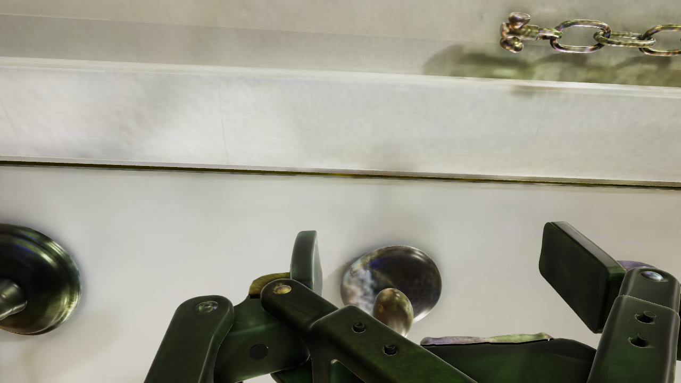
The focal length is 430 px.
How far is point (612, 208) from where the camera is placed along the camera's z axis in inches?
8.68

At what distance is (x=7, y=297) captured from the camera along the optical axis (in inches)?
8.19

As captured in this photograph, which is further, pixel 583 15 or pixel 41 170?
pixel 41 170

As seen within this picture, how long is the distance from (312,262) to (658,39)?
18.2 cm

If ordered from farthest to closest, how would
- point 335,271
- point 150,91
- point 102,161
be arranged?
1. point 335,271
2. point 102,161
3. point 150,91

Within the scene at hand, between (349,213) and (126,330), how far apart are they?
0.148 meters

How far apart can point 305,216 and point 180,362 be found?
134 millimetres

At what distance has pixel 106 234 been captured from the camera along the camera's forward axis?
0.221 metres

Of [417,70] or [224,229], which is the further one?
[224,229]

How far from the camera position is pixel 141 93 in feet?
0.575

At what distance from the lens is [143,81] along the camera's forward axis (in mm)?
173

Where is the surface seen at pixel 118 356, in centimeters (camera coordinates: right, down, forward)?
(-13.2, 9.8, 25.5)

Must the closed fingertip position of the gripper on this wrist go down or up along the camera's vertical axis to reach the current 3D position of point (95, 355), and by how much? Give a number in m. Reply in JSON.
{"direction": "down", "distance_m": 0.080}

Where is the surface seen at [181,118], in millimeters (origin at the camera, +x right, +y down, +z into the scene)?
(-67, -31, 181)

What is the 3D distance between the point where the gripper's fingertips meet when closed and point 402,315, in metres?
0.052

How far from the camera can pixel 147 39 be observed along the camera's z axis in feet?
0.600

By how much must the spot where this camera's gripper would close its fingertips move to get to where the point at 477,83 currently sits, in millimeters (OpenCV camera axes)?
(24, -63, 8)

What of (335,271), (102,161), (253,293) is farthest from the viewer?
(335,271)

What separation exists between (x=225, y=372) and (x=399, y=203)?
0.428ft

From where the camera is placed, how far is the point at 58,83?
173mm

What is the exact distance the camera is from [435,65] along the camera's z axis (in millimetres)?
190

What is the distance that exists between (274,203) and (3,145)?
0.399ft

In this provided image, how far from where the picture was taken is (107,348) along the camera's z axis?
0.827ft

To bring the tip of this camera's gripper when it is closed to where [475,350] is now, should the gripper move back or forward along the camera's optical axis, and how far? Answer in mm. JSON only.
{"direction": "back", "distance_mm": 77}

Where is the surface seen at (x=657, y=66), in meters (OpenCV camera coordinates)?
(0.143, -0.056, 0.192)

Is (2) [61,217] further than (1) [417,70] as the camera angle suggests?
Yes
